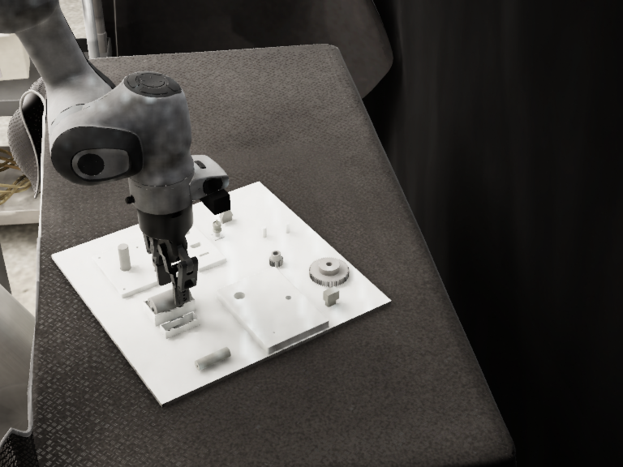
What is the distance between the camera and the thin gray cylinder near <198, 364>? around 1.36 meters
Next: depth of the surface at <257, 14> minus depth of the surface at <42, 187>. around 1.09 meters
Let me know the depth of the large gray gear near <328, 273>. around 1.52 meters
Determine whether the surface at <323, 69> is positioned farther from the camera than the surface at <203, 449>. yes
